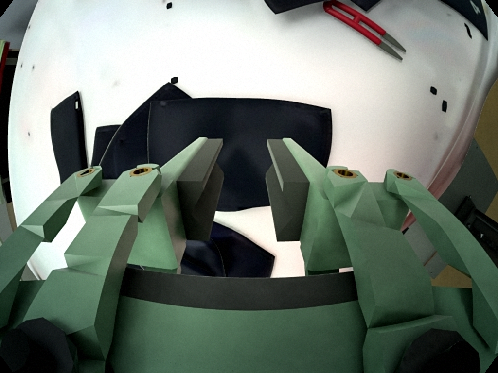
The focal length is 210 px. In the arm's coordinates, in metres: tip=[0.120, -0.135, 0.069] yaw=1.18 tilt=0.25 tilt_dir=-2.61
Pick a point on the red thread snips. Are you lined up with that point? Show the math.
Red thread snips: at (371, 24)
Going straight down, the gripper lands at: (270, 138)
Error right in the picture: about 0.125 m
Error up in the picture: about 0.160 m
Picture right, in the arm's axes = (cos(yaw), sin(yaw)) = (cos(1.18), sin(1.18)) = (0.381, 0.925)
Picture up, in the arm's axes = (-sin(yaw), cos(yaw)) = (-0.925, 0.381)
Move = error right * picture right + error up * picture up = 0.125 * (0.381, 0.925) + 0.160 * (-0.925, 0.381) = (-0.100, 0.177) m
Goal = tip + move = (0.120, -0.135) + (-0.100, 0.177) = (0.020, 0.042) m
Distance to move = sqrt((-0.100)^2 + 0.177^2) = 0.203 m
Lined up (within 0.02 m)? 0.203 >= 0.02, so no
